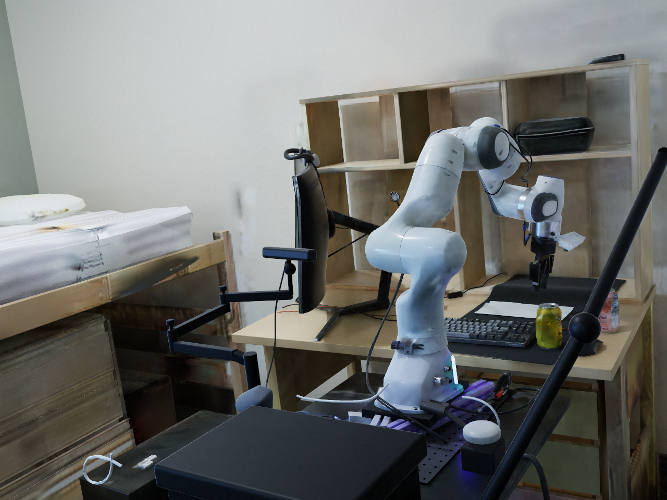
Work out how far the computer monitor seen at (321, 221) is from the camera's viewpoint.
Roughly 220 cm from the viewpoint.

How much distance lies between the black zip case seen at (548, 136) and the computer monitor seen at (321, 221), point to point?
Best guess: 79 cm.

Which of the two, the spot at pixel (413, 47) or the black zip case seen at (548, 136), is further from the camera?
The spot at pixel (413, 47) is the more distant one.

